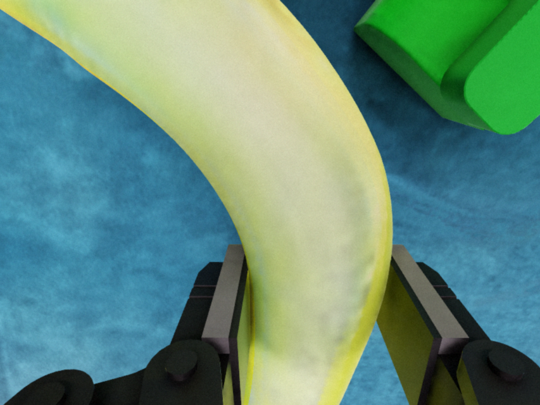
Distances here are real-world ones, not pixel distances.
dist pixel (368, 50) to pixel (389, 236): 11 cm
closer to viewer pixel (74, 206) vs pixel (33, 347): pixel (74, 206)
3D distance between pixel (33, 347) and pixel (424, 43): 29 cm
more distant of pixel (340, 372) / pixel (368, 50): pixel (368, 50)
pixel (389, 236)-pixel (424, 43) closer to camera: pixel (389, 236)
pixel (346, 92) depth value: 7 cm
